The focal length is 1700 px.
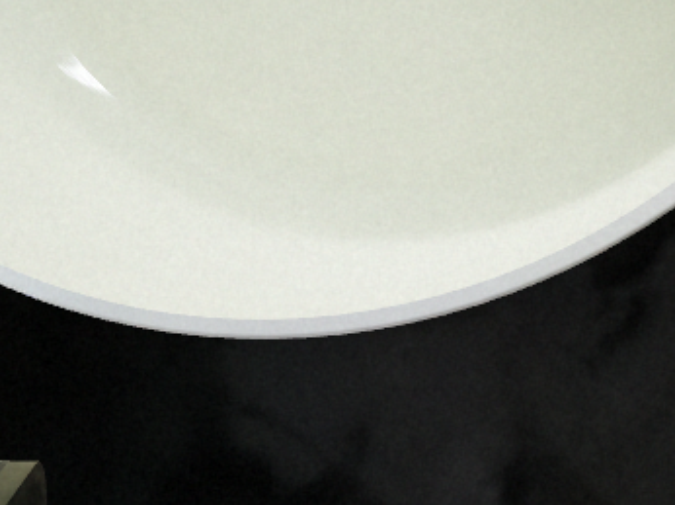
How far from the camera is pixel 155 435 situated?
42.4 centimetres

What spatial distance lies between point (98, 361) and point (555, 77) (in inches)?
5.34

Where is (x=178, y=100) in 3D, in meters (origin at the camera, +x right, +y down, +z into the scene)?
(-0.037, -0.036, 0.401)

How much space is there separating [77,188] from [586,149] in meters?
0.111

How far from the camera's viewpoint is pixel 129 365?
425mm

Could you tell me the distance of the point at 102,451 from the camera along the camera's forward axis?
0.428 m

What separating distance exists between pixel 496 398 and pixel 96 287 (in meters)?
0.131

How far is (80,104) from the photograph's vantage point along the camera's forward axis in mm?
400

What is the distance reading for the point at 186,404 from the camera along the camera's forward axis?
1.383ft

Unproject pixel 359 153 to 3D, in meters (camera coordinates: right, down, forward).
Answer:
(0.005, -0.023, 0.390)

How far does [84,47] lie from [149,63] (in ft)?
0.053

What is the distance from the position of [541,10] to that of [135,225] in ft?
0.339

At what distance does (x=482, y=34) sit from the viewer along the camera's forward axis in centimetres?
38.2

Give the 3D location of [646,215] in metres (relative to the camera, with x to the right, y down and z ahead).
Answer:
(0.050, -0.006, 0.271)

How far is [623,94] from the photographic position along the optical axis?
37.4 cm

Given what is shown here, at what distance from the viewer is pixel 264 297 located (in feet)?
1.015

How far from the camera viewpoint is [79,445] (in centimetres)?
42.9
